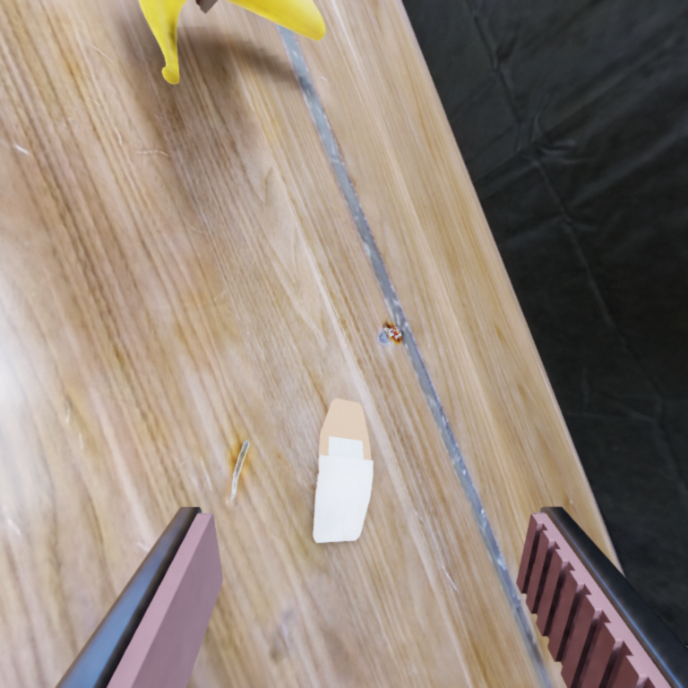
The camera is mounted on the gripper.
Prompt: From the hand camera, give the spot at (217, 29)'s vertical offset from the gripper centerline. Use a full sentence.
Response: The vertical component of the spot at (217, 29)'s offset from the gripper axis, in the wrist image, is 9.1 in up.

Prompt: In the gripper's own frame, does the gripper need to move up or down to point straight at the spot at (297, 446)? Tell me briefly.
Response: Shift down.

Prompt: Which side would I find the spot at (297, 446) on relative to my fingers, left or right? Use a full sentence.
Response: In this image, the spot at (297, 446) sits on the gripper's left.

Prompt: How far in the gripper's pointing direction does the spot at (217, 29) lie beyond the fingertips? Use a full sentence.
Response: The axial distance from the jaws to the spot at (217, 29) is 11.9 in.

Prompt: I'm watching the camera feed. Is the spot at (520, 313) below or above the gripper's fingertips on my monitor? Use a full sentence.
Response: The spot at (520, 313) appears above the gripper's fingertips in the image.

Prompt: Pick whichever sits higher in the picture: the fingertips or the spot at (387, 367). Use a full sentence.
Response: In the picture, the spot at (387, 367) appears higher than the fingertips.

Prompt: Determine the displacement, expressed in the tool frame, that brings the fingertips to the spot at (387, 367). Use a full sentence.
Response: You'd move 1.4 in to the right, 2.3 in down and 9.3 in forward.

